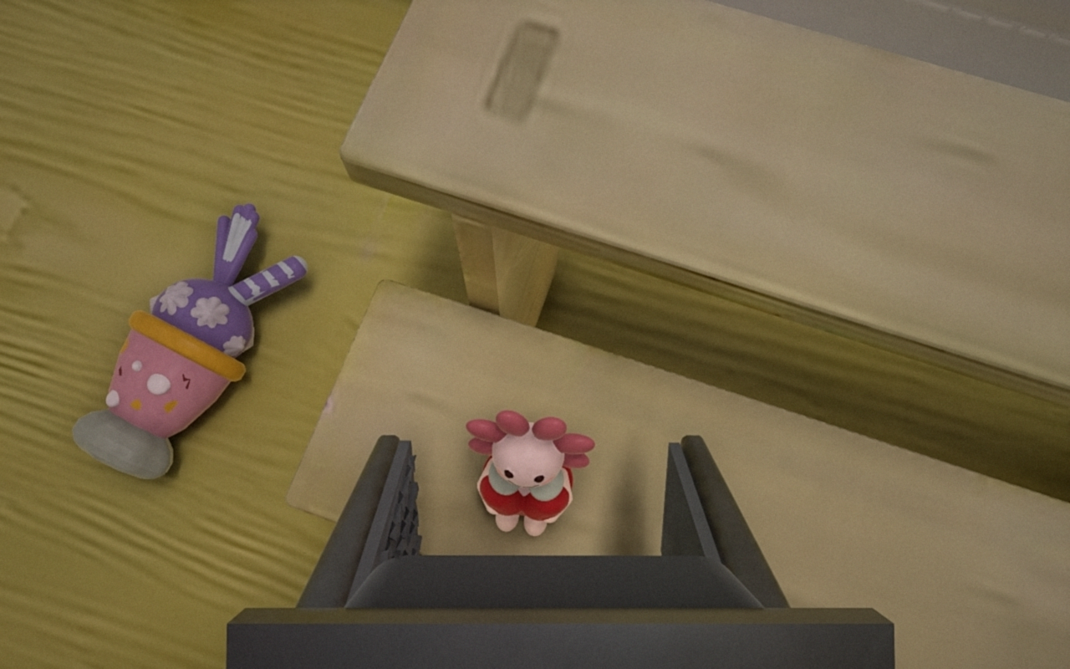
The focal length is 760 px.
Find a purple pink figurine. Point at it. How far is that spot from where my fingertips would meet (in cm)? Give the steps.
Where the fingertips would meet: pixel (540, 495), depth ≈ 14.5 cm
Purple pink figurine: pixel (203, 322), depth ≈ 27.7 cm
Ahead = object depth − fingertip depth = 27.7 − 14.5 = 13.2 cm
Right of the fingertips ≈ -12.1 cm
Down from the fingertips ≈ -3.5 cm
Distance = √(ahead² + right² + down²) = √(13.2² + (-12.1)² + (-3.5)²) = 18.2 cm
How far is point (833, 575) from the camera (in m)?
0.184
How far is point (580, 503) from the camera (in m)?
0.188
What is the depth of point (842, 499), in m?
0.189
